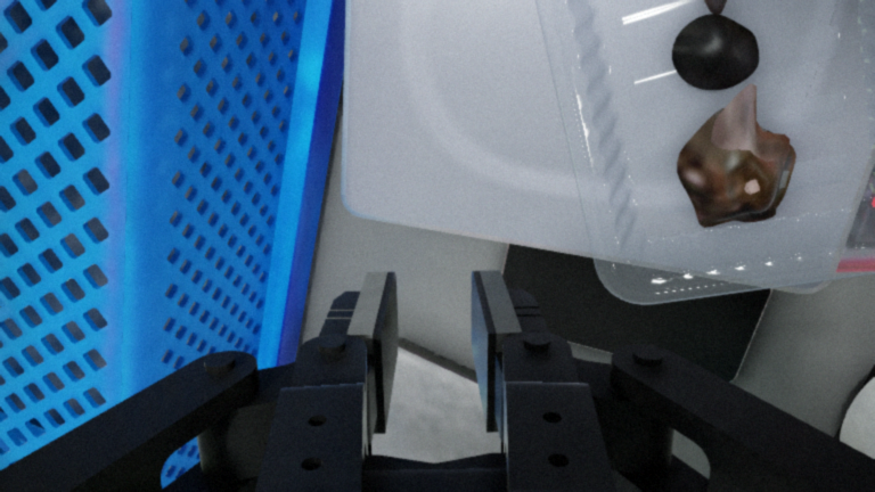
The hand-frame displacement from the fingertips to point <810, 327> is 9 in right, 4 in down and 8 in forward.
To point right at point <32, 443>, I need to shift 9 in left and 6 in down.
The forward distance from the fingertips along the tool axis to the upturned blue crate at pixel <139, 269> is 6 in.
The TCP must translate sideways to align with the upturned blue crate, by 5 in left.
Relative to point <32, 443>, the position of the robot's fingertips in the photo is higher.
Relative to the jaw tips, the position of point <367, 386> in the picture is lower.
